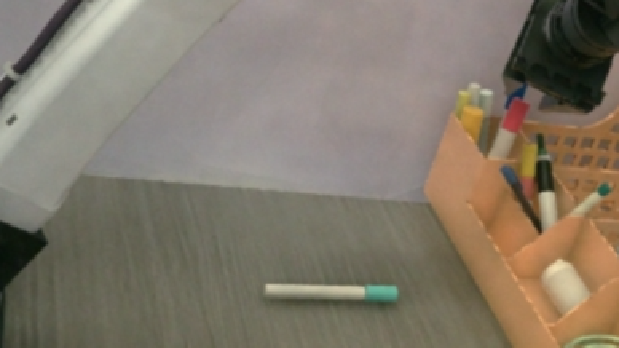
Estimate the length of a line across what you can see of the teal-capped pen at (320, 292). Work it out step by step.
True size: about 10.7 cm
Opposite edges: (263, 291), (397, 294)
Size in pixels = sqrt((397 - 263)^2 + (294 - 291)^2) = 134 px
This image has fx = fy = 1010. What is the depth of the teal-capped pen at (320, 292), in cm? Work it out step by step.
Distance = focal length * true size / size in pixels = 1010 * 10.7 / 134 = 80.6 cm
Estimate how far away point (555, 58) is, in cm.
82.2
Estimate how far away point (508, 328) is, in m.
0.811
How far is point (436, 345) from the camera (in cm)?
77.4
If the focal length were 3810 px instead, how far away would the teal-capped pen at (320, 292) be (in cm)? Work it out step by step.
Distance = focal length * true size / size in pixels = 3810 * 10.7 / 134 = 304.2 cm
